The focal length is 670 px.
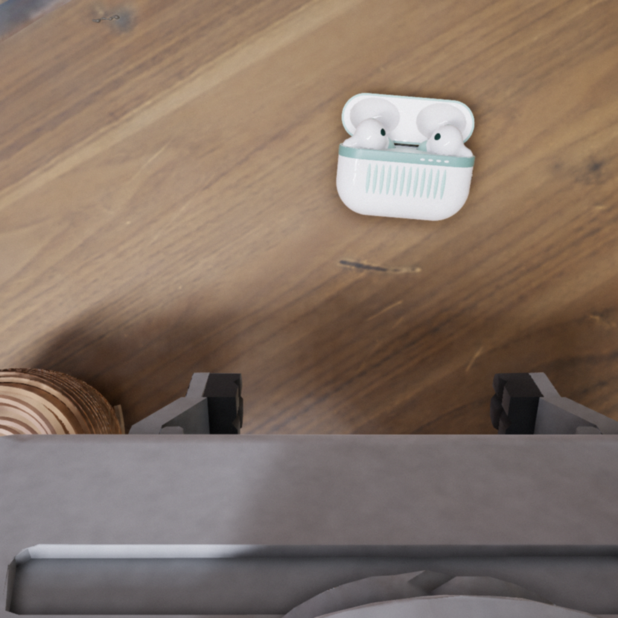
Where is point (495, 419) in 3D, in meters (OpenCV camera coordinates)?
(0.057, 0.034, 0.205)

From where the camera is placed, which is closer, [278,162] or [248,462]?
[248,462]

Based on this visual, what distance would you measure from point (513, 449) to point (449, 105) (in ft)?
0.663

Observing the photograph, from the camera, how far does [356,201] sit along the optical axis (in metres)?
0.298

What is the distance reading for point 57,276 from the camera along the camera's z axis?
12.34 inches

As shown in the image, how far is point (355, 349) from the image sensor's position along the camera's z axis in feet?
1.020

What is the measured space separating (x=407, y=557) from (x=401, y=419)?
0.186 metres

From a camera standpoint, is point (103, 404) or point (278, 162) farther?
point (278, 162)

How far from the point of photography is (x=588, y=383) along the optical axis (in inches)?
12.19

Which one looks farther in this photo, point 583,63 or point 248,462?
point 583,63

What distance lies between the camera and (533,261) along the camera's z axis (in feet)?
1.028

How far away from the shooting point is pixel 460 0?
12.67 inches

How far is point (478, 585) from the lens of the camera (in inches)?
3.89

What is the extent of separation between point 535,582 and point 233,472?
0.063m

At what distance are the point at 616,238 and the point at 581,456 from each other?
19.8 centimetres

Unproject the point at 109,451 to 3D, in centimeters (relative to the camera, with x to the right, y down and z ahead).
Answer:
(-4.5, 3.2, 15.0)

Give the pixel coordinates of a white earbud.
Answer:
(448, 145)

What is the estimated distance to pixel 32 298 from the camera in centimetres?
31.3
